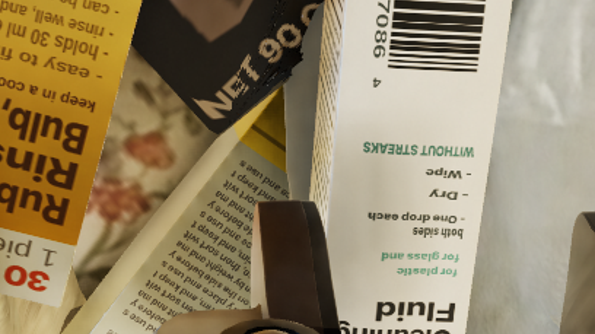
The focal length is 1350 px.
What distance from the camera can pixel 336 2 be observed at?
0.720 feet

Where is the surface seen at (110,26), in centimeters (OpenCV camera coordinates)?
(-2.9, -2.2, 20.8)

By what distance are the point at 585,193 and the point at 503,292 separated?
2.2 centimetres

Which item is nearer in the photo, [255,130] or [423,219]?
[423,219]

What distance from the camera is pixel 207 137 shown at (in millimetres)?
289

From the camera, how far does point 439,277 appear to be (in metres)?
0.21

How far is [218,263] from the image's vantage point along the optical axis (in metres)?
0.28

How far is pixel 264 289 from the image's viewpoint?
0.465 feet

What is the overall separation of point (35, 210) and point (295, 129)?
0.06 metres

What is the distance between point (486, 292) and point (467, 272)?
2.3cm

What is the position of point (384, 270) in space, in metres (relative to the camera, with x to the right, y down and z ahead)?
(0.014, 0.016, 0.213)

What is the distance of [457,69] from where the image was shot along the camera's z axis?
8.08 inches

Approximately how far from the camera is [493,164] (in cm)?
24.0

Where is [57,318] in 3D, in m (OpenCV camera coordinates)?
(-0.051, 0.032, 0.282)

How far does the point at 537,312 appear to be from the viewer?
0.23 metres

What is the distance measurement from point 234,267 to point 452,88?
93mm

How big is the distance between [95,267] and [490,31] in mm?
128

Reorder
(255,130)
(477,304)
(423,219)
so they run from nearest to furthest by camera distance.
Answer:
(423,219), (477,304), (255,130)

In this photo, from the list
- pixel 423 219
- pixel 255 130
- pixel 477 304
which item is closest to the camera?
pixel 423 219

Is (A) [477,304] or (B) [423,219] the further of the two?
(A) [477,304]

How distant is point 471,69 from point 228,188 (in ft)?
0.28

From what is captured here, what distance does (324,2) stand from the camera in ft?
0.83
